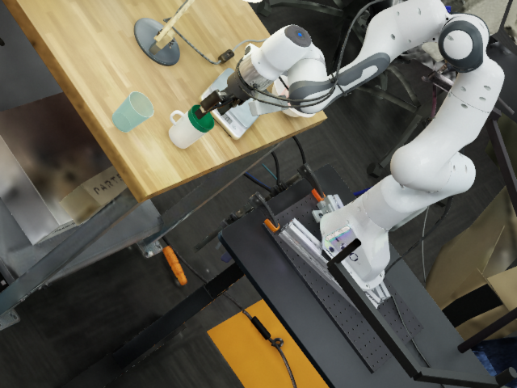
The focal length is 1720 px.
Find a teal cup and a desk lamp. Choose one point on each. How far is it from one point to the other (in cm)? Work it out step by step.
Teal cup: at (129, 111), depth: about 415.8 cm
Desk lamp: at (150, 30), depth: about 450.6 cm
Offset in the image plane: about 23.0 cm
Depth offset = 450.6 - 415.8 = 34.8 cm
Straight-line distance = sqrt(offset in the image plane^2 + depth offset^2) = sqrt(23.0^2 + 34.8^2) = 41.7 cm
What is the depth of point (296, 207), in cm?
440.0
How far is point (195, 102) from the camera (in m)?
4.487
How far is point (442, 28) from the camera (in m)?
4.082
